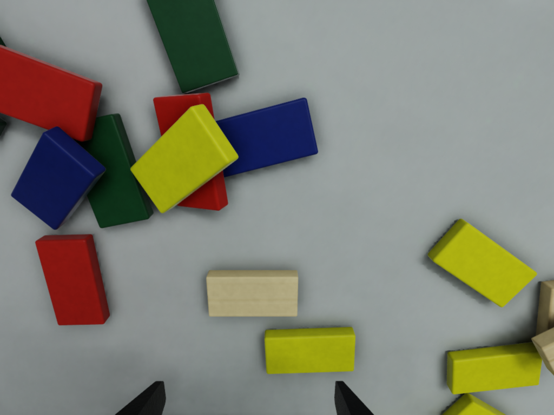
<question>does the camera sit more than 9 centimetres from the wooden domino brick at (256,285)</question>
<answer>Yes.</answer>
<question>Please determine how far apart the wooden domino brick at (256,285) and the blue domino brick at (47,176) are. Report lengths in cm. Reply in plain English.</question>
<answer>Estimated: 9.0 centimetres.</answer>
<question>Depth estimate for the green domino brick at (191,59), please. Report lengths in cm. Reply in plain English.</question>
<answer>Its depth is about 11.9 centimetres.</answer>
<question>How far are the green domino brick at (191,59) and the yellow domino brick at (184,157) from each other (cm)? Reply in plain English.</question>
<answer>It's about 3.5 centimetres.</answer>
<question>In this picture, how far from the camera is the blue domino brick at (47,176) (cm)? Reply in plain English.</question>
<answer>The camera is 12.3 centimetres from the blue domino brick at (47,176).</answer>
